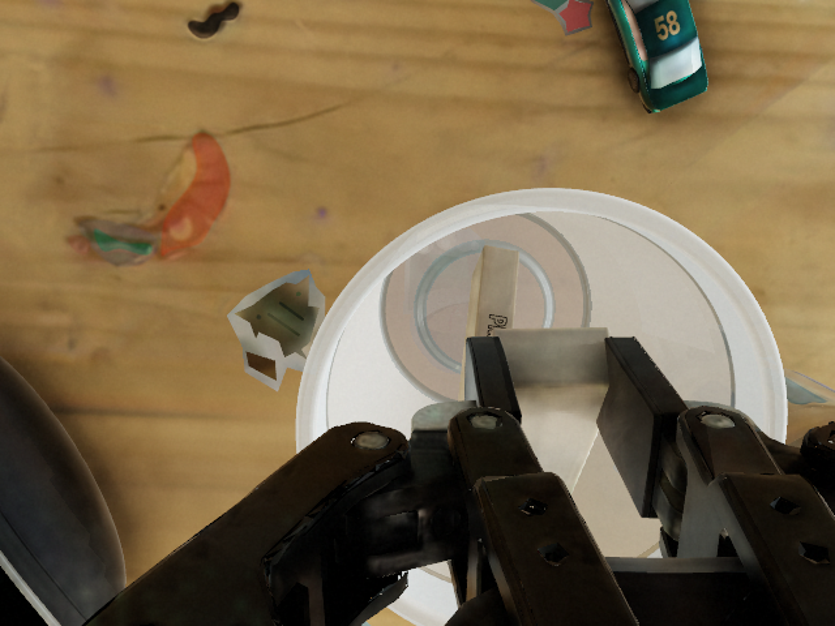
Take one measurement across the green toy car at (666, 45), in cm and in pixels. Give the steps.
Real size: about 2.7 cm
Edges: (624, 58), (698, 37)
Size in the image = sqrt((698 - 624)^2 + (58 - 37)^2) = 77 px
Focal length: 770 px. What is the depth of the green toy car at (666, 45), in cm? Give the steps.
Distance = focal length * real size / size in the image = 770 * 2.7 / 77 = 27.0 cm
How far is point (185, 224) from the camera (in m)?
0.31
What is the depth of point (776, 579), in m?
0.08
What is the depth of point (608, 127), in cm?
30.1
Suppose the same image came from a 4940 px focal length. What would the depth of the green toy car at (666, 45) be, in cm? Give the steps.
Distance = focal length * real size / size in the image = 4940 * 2.7 / 77 = 173.2 cm
